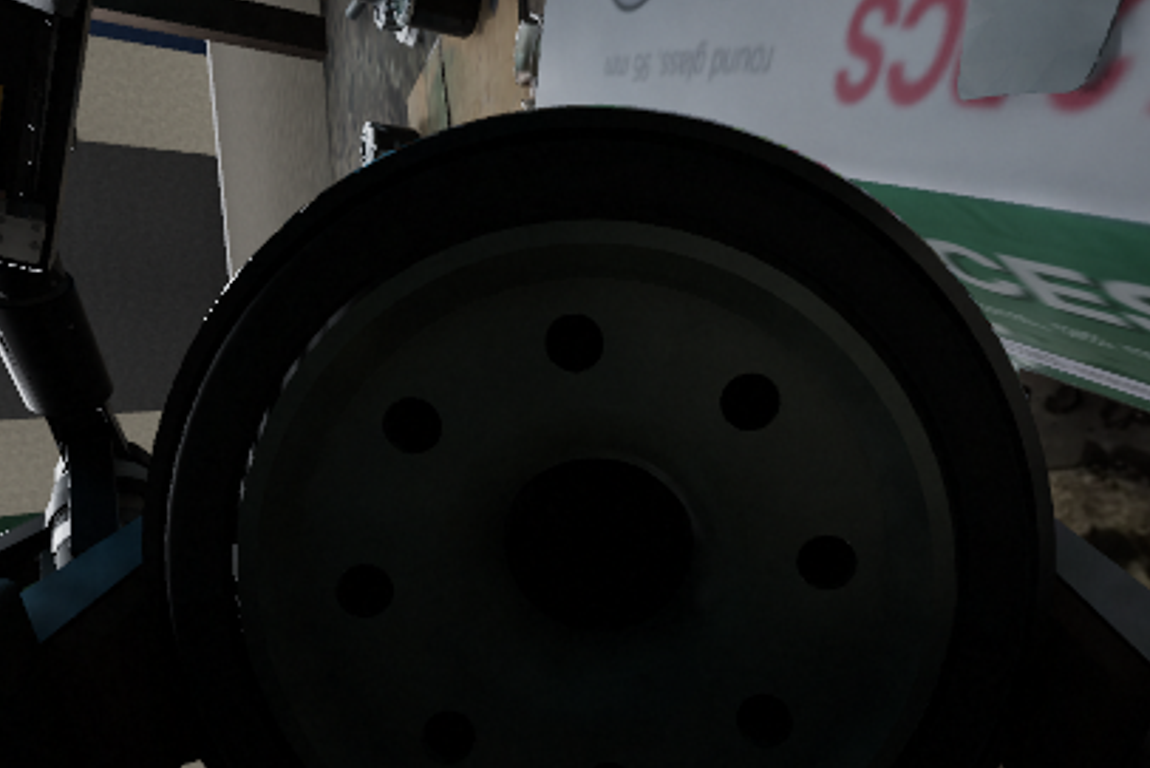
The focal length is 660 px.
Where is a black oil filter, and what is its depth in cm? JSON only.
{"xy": [559, 568], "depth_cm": 7.5}
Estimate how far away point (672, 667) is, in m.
0.05
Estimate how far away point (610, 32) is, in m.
0.20
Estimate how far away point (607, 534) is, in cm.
9.4
